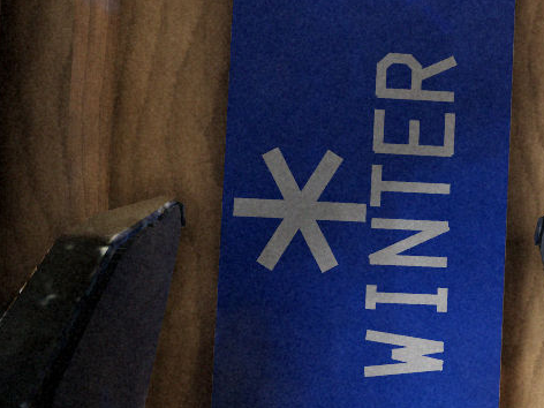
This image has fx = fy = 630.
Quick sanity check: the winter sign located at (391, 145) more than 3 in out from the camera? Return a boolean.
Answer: True
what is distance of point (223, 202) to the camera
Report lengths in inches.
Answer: Roughly 4.2 in.
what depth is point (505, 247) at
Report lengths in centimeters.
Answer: Roughly 10.4 cm.
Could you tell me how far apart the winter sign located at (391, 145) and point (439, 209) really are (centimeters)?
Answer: Roughly 1.3 cm.
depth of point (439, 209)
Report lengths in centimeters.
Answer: Roughly 10.4 cm.
